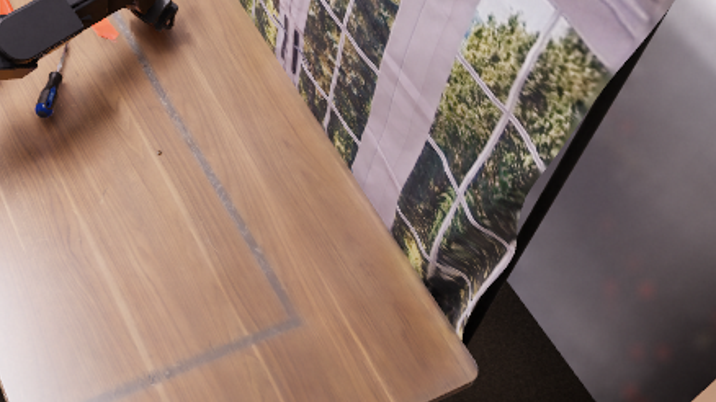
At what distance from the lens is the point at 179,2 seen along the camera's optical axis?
6.905ft

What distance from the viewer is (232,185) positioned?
72.26 inches

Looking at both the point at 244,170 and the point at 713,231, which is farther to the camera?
the point at 713,231

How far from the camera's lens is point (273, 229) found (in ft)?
5.883

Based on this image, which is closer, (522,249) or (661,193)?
(522,249)

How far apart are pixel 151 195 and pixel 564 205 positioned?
4.073ft

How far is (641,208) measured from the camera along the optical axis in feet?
7.743

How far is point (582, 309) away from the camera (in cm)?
265.9

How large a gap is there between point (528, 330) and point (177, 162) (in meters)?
1.374

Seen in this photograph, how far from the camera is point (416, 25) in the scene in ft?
5.071

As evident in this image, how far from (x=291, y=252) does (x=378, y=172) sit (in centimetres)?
22.2

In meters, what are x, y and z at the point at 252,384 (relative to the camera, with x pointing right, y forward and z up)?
(-0.174, 1.597, -0.304)

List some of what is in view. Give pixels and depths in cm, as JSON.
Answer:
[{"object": "screwdriver", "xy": [51, 89], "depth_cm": 184.6}]

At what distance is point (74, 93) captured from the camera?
1.892 metres

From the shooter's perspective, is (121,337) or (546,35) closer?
(546,35)

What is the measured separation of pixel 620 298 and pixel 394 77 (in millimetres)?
1163

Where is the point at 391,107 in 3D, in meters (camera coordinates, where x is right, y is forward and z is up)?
(0.059, 1.699, 0.165)

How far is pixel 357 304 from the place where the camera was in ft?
5.680
